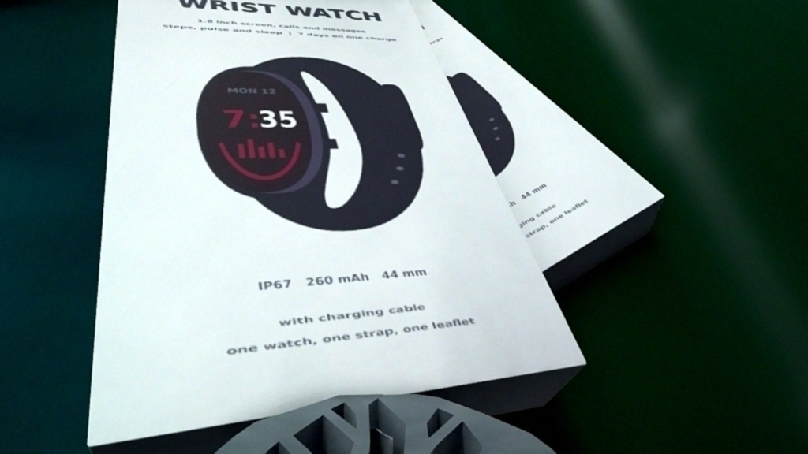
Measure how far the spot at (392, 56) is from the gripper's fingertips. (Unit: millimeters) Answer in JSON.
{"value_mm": 120}
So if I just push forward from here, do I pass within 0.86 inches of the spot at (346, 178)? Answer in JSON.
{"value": false}
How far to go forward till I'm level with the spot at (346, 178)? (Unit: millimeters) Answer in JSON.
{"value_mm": 38}
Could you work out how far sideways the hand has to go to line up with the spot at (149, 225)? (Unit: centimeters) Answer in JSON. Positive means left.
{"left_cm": 5.1}
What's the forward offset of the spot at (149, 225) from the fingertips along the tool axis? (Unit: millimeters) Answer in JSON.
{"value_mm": 13}
